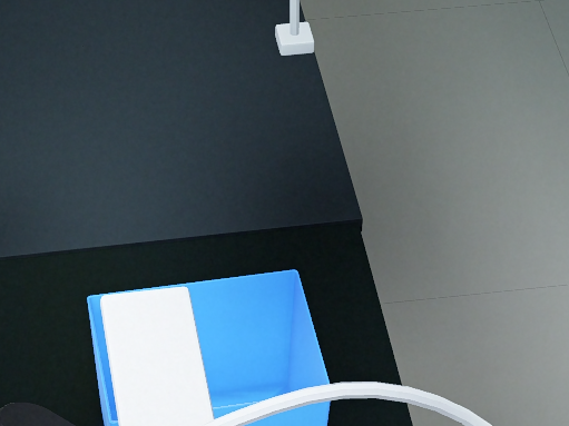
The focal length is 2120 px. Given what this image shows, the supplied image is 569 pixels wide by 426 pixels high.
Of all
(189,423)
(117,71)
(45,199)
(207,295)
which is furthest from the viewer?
(117,71)

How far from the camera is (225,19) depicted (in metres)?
3.11

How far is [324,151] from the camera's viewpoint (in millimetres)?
2899

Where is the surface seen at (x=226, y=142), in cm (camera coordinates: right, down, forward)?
(-7.9, -9.6, 290.9)

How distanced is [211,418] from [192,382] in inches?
1.74

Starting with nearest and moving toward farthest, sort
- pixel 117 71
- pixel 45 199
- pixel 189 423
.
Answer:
pixel 189 423, pixel 45 199, pixel 117 71

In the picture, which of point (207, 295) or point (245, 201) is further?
point (245, 201)

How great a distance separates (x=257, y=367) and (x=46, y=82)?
65.0cm

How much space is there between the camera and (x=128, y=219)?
110.02 inches

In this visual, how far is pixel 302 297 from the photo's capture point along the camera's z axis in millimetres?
2437

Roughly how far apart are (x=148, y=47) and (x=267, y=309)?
0.69m

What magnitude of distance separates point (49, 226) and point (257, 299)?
0.42 meters

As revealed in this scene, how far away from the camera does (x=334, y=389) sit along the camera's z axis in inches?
69.40

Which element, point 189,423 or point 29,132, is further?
point 29,132

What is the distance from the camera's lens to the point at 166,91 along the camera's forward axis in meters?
2.99

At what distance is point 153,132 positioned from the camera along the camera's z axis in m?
2.92

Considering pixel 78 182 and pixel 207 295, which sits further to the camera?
pixel 78 182

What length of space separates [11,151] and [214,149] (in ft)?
0.90

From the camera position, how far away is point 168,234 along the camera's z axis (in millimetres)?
2776

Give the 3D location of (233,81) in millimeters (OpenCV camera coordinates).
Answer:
(-72, -186, 3005)

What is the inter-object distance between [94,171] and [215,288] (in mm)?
463

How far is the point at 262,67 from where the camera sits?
9.939 ft

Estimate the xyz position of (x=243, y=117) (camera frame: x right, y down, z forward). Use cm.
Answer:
(-5.7, -13.3, 294.9)
